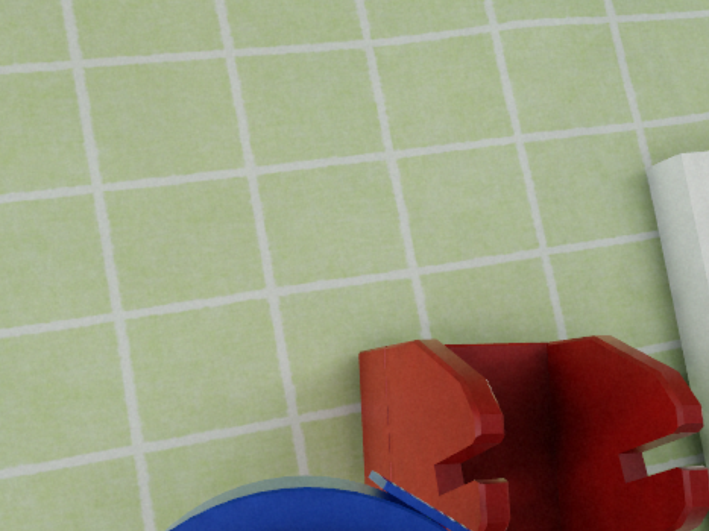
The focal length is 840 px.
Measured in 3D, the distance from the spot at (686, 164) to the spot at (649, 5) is 7 centimetres.
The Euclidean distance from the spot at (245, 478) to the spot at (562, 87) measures 17 centimetres.
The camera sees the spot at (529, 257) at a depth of 29 centimetres.
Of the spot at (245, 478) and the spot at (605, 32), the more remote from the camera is the spot at (605, 32).
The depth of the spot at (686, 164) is 29 centimetres.
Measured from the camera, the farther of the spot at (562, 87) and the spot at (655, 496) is the spot at (562, 87).
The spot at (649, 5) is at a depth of 32 centimetres.
